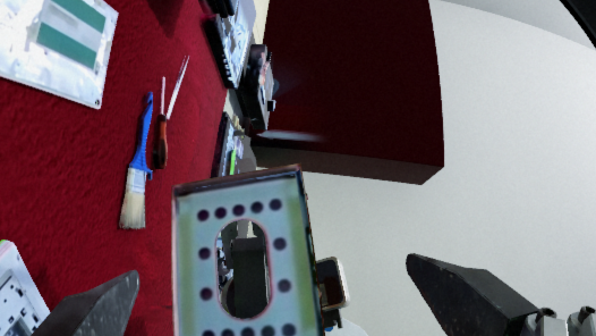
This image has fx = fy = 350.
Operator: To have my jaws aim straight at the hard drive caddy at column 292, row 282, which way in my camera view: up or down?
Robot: Down from the camera's view.
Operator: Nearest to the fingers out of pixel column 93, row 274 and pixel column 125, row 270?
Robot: That's pixel column 93, row 274.
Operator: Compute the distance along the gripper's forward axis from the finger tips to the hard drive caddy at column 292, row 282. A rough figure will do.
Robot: Something like 3 centimeters.
